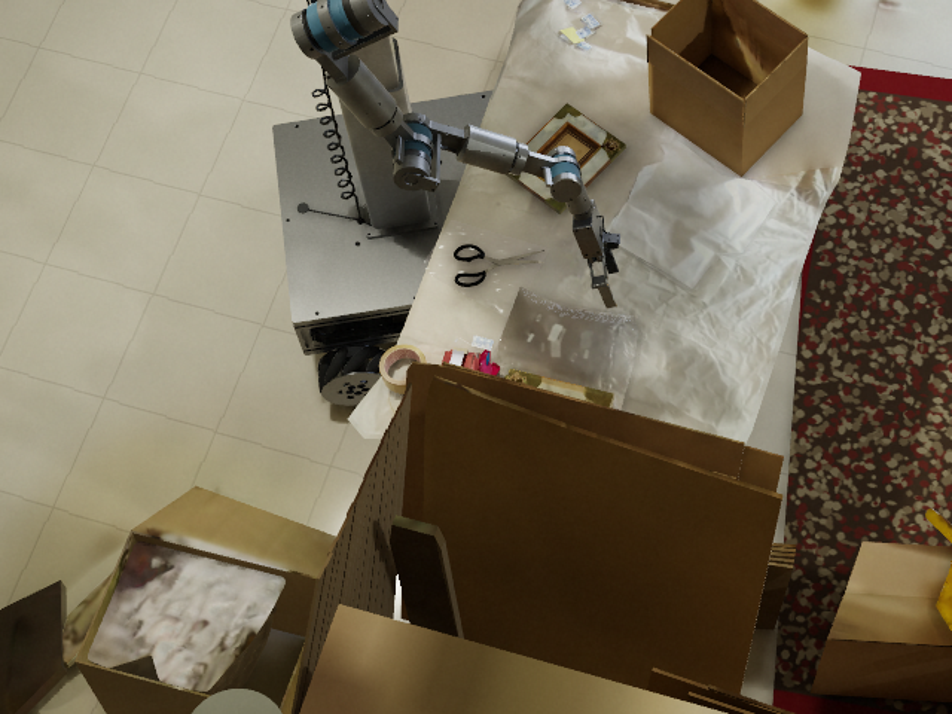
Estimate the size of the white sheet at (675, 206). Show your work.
Real span ≈ 29.1 cm
Edges: (635, 183), (745, 248)
Apparent span = sqrt((745 - 635)^2 + (248 - 183)^2) = 128 px
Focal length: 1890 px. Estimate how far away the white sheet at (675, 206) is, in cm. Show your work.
Distance = focal length * real span / apparent span = 1890 * 29.1 / 128 = 429.7 cm
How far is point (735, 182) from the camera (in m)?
4.205
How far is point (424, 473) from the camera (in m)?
3.899
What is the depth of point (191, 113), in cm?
503.7
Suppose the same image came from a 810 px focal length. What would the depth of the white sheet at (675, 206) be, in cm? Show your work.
Distance = focal length * real span / apparent span = 810 * 29.1 / 128 = 184.1 cm
